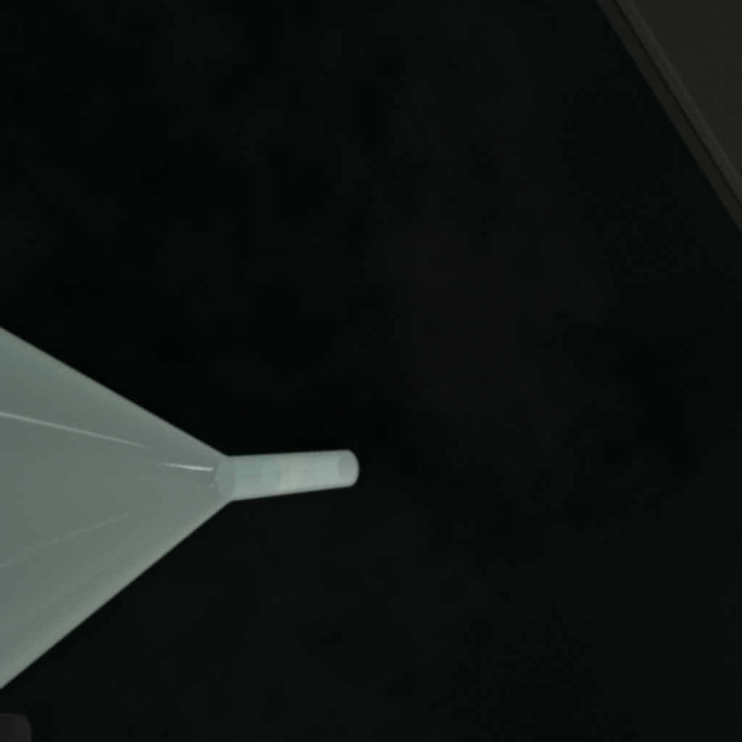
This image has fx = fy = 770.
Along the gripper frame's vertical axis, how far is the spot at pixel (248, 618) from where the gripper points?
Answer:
Down 2.9 cm.
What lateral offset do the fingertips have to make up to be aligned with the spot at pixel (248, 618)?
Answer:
Left 4.0 cm.
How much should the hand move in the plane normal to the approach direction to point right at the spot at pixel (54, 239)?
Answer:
Left 8.4 cm / up 7.7 cm.
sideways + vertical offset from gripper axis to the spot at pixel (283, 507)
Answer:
Left 3.0 cm / up 0.3 cm.
